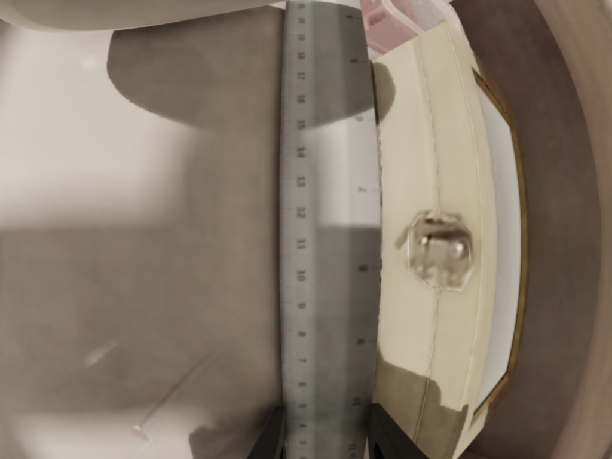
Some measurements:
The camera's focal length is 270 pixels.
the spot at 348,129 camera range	9 centimeters
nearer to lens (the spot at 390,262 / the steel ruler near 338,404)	the steel ruler near 338,404
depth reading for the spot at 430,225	9 centimeters
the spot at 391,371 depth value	10 centimeters
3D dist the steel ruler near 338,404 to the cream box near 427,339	4 centimeters
